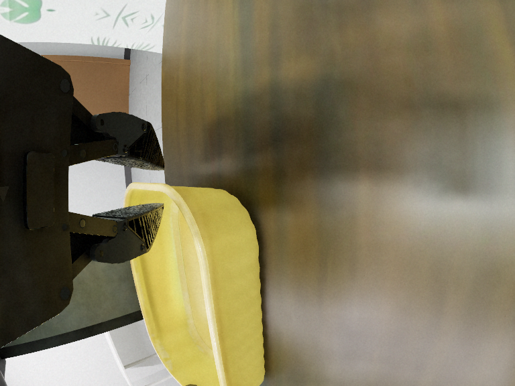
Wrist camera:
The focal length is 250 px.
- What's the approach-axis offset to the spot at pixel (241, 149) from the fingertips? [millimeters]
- Looks like 12 mm.
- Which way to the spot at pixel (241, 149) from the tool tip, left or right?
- Right!
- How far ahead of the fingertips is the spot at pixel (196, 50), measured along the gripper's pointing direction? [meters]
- 0.043 m ahead.
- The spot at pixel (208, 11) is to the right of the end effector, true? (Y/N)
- Y.
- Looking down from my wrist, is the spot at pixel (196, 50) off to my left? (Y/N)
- N.
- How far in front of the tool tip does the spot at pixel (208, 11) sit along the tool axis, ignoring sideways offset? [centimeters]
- It's 2.6 cm.
